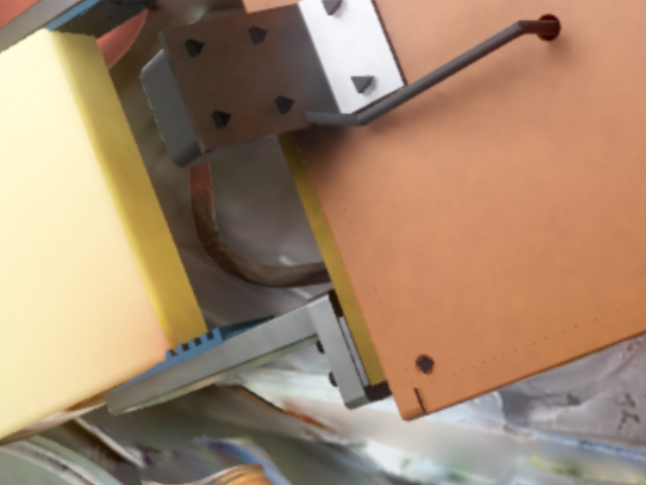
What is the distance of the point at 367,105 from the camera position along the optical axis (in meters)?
0.358

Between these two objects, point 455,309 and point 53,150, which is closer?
point 455,309

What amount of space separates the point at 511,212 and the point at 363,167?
3.5 centimetres

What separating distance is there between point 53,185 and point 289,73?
88 mm

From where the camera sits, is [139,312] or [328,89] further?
[139,312]

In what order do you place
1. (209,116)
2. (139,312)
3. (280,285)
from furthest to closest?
(280,285)
(139,312)
(209,116)

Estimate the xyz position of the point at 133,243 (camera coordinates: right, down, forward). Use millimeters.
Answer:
(-46, 0, 410)

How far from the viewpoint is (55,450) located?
2.214ft

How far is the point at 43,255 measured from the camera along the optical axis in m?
0.420

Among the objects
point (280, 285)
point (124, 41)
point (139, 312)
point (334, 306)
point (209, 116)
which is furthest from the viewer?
point (280, 285)

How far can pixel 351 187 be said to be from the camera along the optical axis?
0.363m

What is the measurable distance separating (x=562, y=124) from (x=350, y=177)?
0.050 metres

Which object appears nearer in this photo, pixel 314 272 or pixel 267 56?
pixel 267 56

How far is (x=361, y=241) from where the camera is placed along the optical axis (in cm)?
36.3

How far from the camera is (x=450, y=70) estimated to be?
1.108 feet

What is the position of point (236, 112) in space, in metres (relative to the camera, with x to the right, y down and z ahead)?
(-0.018, -0.027, 0.348)

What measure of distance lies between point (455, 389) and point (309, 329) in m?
0.044

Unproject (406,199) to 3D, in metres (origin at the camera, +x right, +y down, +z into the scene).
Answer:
(0.017, -0.009, 0.356)

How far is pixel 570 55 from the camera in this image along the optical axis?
334mm

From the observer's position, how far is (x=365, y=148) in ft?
1.182

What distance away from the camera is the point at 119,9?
42.0cm

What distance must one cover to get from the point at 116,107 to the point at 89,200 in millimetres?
28
